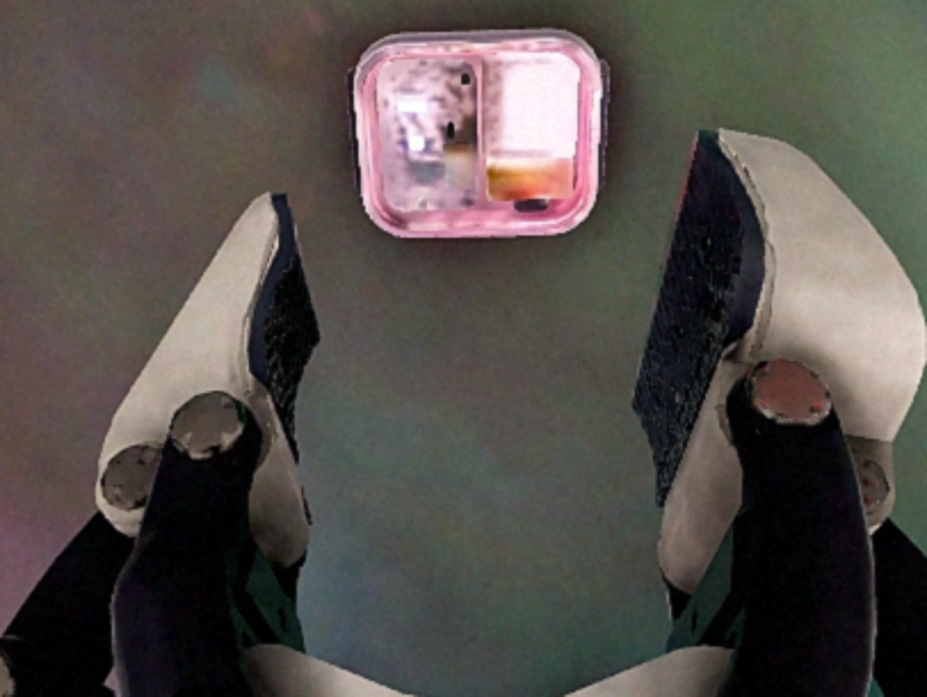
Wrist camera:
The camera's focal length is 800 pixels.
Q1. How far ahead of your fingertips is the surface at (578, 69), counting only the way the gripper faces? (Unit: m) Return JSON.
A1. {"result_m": 0.029}

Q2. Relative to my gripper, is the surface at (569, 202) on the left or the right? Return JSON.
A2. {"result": "right"}

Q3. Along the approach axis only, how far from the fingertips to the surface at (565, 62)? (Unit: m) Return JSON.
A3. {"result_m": 0.029}

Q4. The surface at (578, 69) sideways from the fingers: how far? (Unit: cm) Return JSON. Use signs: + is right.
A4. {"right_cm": 1.8}

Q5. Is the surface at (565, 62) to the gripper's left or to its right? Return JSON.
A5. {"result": "right"}

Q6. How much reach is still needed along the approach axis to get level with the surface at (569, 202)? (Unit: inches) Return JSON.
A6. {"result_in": 0.7}

